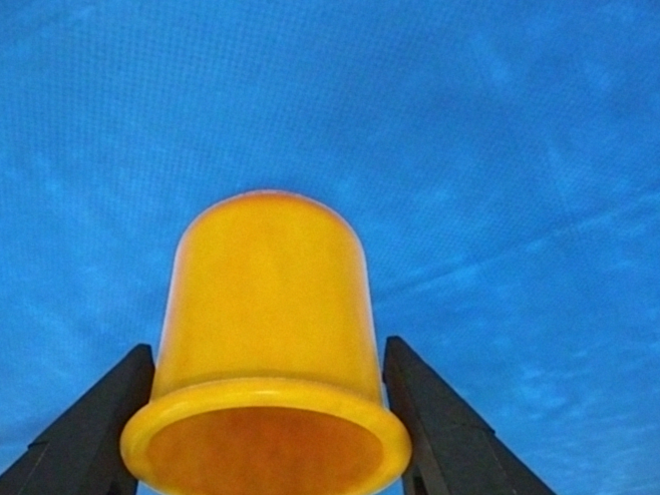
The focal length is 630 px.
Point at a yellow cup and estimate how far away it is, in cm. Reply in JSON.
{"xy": [217, 416], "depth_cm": 16.1}
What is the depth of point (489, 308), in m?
0.272
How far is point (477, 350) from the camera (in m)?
0.298
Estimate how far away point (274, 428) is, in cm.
16.3
